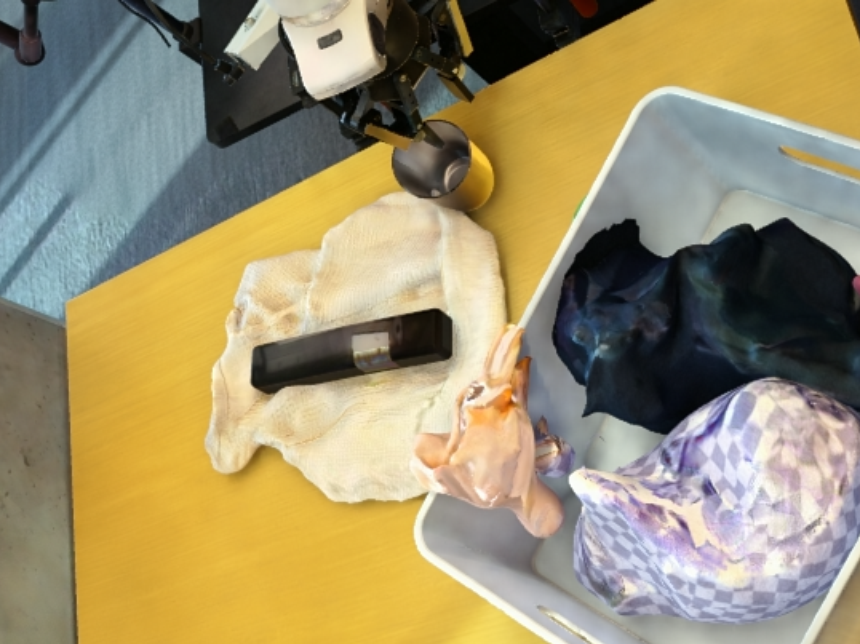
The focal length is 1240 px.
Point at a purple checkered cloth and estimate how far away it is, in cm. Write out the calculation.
Position in the image: (750, 544)
Edges: (682, 422), (782, 615)
Apparent size = √((782 - 682)² + (615 - 422)²) = 217 px
Actual size ≈ 14.8 cm
Depth = focal length × actual size / apparent size = 1240 × 14.8 / 217 = 84.6 cm
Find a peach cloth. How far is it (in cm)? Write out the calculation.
Position in the image: (499, 445)
Edges: (410, 454), (532, 429)
Apparent size = √((532 - 410)² + (454 - 429)²) = 125 px
Actual size ≈ 9.1 cm
Depth = focal length × actual size / apparent size = 1240 × 9.1 / 125 = 90.3 cm
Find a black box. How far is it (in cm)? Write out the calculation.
Position in the image: (362, 350)
Edges: (345, 326), (356, 376)
Apparent size = √((356 - 345)² + (376 - 326)²) = 51 px
Actual size ≈ 4.8 cm
Depth = focal length × actual size / apparent size = 1240 × 4.8 / 51 = 116.7 cm
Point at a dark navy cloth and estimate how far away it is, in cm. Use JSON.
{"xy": [660, 328], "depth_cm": 85.7}
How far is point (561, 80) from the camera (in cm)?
115.2
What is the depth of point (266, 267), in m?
1.245
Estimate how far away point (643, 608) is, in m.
0.923
